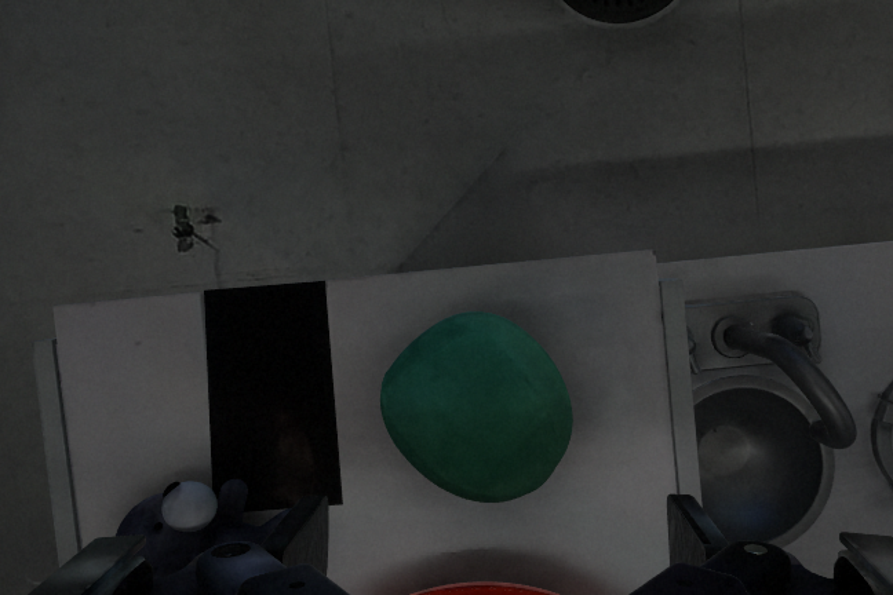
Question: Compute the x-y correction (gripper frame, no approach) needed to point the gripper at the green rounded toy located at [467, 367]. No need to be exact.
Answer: 1 centimeter left, 3 centimeters up

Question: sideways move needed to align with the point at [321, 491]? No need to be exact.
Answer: 7 centimeters left

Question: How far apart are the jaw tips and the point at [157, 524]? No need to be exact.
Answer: 14 centimeters

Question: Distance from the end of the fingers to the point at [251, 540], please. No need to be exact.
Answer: 13 centimeters

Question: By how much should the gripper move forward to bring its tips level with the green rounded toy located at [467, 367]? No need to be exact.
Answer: 5 centimeters

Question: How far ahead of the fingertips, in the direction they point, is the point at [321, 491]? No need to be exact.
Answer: 10 centimeters

